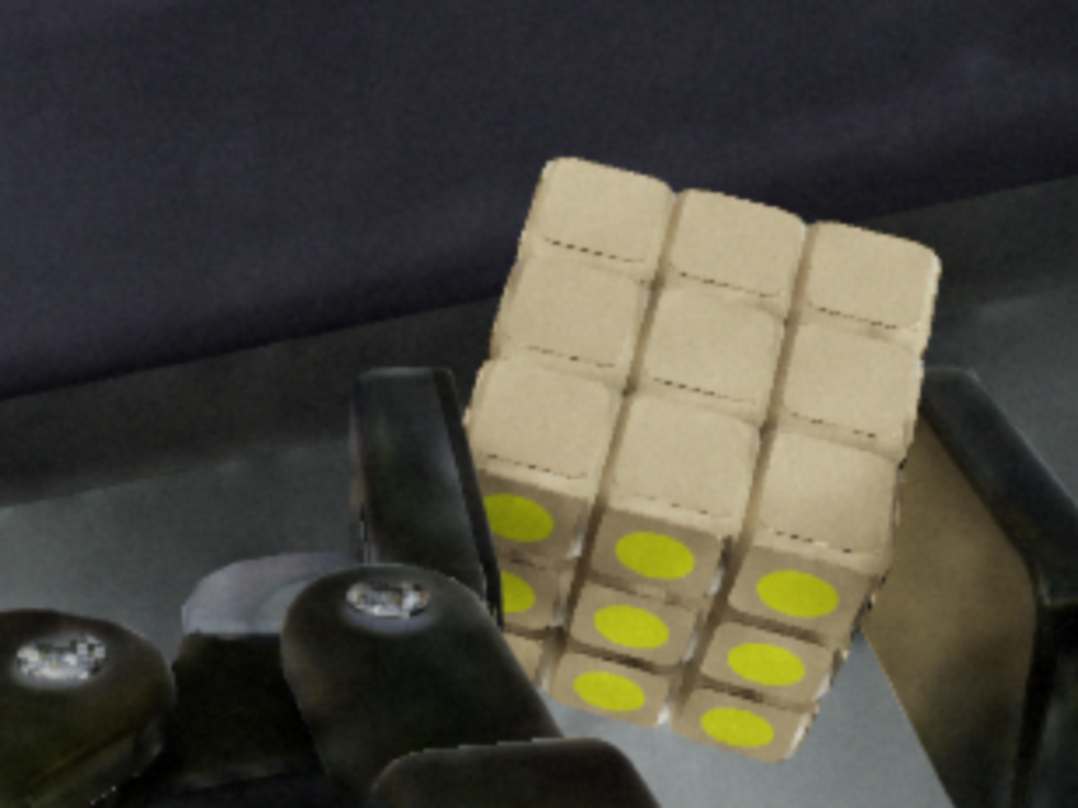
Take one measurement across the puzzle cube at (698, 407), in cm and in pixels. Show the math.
Real size ≈ 4.1 cm
Opposite edges: (620, 720), (749, 203)
Size in pixels = √((749 - 620)² + (720 - 203)²) = 533 px
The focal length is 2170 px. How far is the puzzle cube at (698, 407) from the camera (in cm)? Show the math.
Depth = focal length · real size / size in pixels = 2170 · 4.1 / 533 = 16.7 cm
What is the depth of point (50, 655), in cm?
11.6
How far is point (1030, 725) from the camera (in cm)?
13.4
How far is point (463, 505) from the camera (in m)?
0.140
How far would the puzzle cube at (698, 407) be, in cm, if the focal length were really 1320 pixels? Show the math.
Depth = focal length · real size / size in pixels = 1320 · 4.1 / 533 = 10.2 cm
